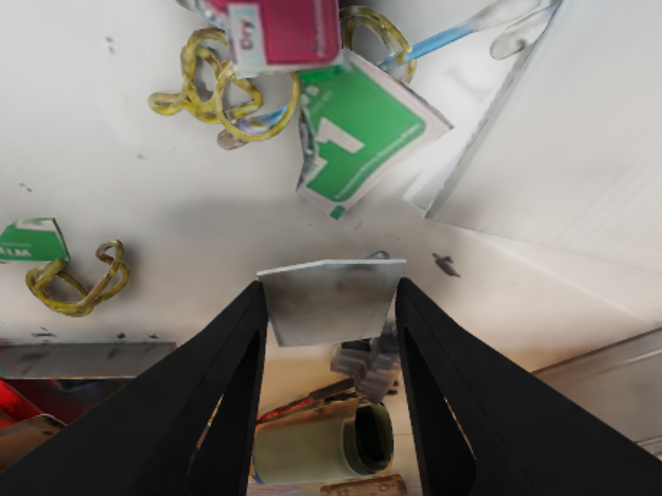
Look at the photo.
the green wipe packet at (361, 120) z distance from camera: 92 mm
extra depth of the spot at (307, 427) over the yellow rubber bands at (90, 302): 42 mm
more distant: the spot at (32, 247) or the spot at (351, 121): the spot at (32, 247)
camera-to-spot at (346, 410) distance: 165 mm
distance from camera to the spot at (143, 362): 152 mm
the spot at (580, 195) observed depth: 111 mm
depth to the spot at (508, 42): 81 mm
